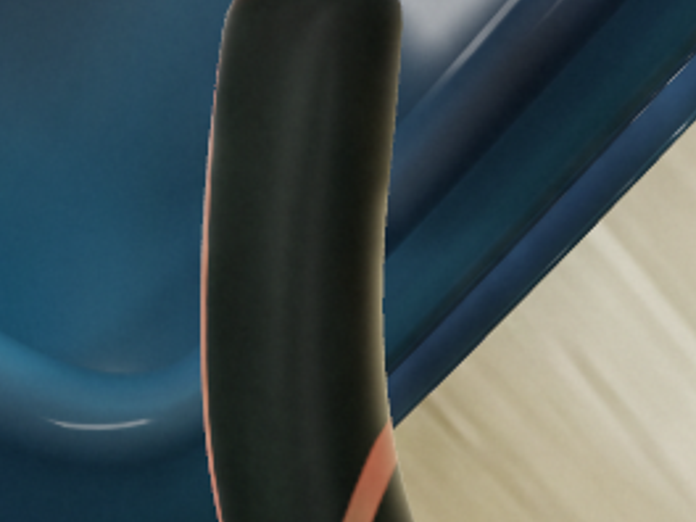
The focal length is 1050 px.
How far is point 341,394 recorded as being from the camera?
0.235 ft

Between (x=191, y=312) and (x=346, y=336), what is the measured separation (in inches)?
5.01

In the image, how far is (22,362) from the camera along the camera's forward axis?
0.20 m

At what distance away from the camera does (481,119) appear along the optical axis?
173 mm

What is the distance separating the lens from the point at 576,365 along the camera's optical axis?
0.614 feet

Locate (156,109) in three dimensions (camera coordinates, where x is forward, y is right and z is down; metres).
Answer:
(0.187, -0.031, -0.025)

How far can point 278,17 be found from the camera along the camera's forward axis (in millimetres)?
66

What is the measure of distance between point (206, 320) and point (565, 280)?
0.12m

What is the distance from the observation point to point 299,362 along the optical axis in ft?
0.23

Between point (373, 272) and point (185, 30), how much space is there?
119mm

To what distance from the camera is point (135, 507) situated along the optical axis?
18.2 cm

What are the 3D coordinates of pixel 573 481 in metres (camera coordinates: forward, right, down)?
(0.193, 0.042, 0.042)

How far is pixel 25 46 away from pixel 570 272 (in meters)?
0.10

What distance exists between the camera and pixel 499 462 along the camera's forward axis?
0.641 feet

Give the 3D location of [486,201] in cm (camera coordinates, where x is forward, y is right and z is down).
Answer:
(14.5, 1.9, -0.8)

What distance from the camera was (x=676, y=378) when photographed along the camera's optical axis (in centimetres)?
18.4

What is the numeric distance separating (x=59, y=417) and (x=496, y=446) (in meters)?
0.08
